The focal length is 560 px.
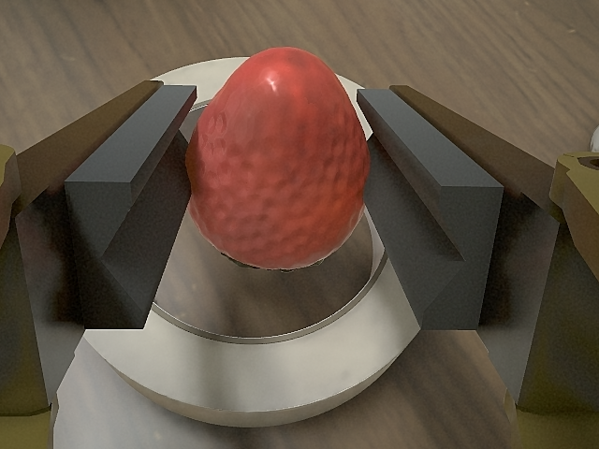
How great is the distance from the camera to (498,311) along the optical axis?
0.223ft

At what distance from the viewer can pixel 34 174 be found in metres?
0.063

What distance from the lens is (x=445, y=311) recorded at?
0.073 m

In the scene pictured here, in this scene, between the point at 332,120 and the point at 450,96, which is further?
the point at 450,96

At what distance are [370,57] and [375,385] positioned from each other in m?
0.128

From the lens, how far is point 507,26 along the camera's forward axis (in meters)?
0.237

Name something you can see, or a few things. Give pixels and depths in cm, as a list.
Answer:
- red strawberry (269, 172): 10.3 cm

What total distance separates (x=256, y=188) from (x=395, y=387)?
0.283 feet

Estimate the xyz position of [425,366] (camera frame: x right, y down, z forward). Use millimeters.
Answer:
(37, 42, 166)

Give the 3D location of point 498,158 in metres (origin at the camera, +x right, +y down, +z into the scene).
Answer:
(0.026, -0.009, 0.075)

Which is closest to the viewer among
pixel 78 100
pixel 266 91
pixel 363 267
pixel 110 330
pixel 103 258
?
pixel 103 258

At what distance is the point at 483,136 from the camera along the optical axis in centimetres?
8.6

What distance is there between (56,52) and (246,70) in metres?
0.149

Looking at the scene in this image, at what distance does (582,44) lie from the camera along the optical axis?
0.770 feet

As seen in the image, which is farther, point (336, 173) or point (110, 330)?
point (110, 330)

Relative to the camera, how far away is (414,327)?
145mm

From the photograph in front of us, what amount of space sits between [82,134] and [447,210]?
0.052 meters

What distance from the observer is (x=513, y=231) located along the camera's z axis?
64 millimetres
